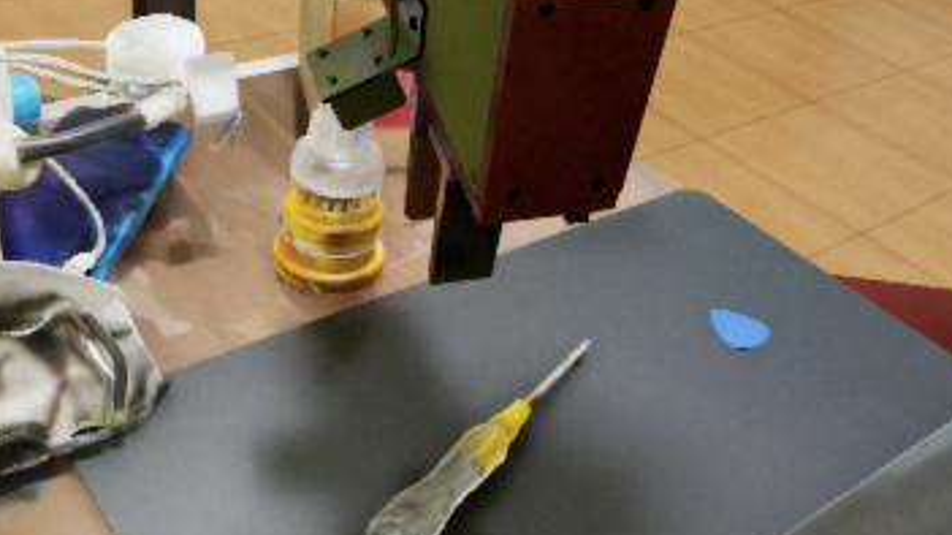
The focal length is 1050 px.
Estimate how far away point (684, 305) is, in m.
0.537
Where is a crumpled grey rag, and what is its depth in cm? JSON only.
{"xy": [50, 373], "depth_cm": 40.9}
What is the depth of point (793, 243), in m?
1.938
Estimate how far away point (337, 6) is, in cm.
54.1
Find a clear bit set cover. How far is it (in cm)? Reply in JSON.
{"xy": [324, 161], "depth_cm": 48.1}
